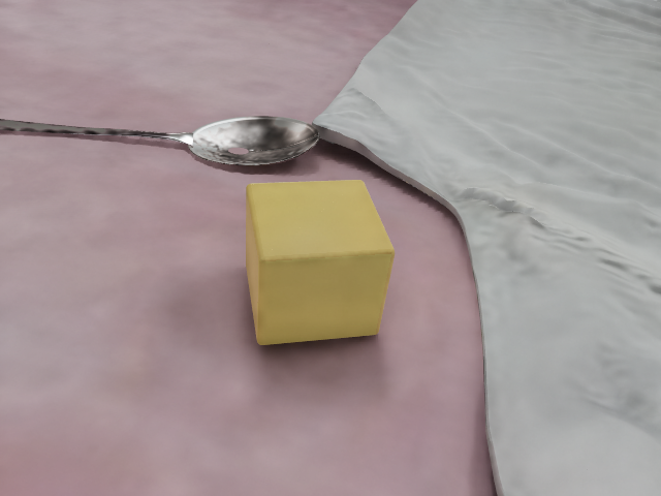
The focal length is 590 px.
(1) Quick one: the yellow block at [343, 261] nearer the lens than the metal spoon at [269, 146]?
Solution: yes
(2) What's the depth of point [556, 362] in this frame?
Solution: roughly 16.8 cm
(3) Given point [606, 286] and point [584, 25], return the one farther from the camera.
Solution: point [584, 25]
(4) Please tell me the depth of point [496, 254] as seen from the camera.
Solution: roughly 20.3 cm
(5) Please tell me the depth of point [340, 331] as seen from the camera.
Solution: roughly 16.9 cm
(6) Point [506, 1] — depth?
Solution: roughly 46.2 cm
